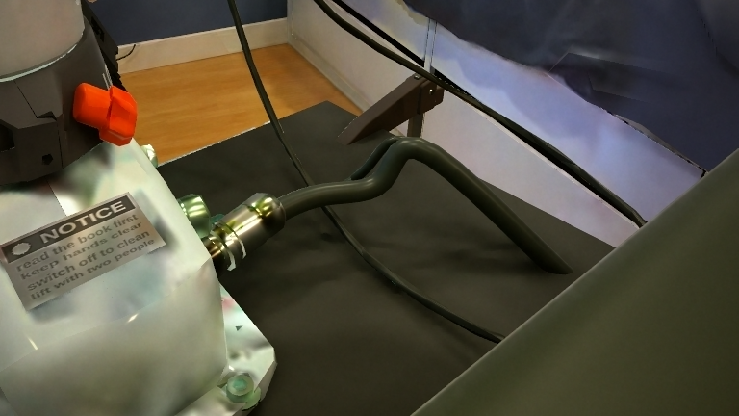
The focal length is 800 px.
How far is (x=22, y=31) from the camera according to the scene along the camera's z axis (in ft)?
1.002

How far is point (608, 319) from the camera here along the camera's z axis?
19.3cm

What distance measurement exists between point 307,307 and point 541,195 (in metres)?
1.326

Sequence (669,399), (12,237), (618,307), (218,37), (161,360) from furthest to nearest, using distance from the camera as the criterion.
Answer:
(218,37) → (161,360) → (12,237) → (618,307) → (669,399)

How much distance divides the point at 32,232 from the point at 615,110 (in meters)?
1.254

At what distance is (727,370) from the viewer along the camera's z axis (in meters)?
0.181

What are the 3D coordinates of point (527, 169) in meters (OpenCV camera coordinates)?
(0.337, -0.081, 1.704)

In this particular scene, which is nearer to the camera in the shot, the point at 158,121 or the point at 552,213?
the point at 552,213

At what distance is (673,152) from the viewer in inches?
53.52

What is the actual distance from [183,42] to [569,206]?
1.372 m

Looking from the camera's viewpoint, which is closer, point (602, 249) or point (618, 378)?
point (618, 378)

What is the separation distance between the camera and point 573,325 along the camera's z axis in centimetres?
19.2

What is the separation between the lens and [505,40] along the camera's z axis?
1634mm

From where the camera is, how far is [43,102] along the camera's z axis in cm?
30.9

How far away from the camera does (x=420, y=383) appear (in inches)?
15.11

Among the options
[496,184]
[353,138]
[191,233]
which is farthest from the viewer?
[496,184]

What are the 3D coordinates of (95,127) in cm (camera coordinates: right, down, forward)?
(-11.2, -3.3, 32.6)

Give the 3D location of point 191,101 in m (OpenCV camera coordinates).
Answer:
(-0.505, -0.302, 2.277)

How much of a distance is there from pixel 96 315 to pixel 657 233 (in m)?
0.208

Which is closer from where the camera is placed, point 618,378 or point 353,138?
point 618,378

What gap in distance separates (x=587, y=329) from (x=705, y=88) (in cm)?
116.6

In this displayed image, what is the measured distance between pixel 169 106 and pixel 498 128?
979 millimetres

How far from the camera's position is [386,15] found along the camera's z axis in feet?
6.765
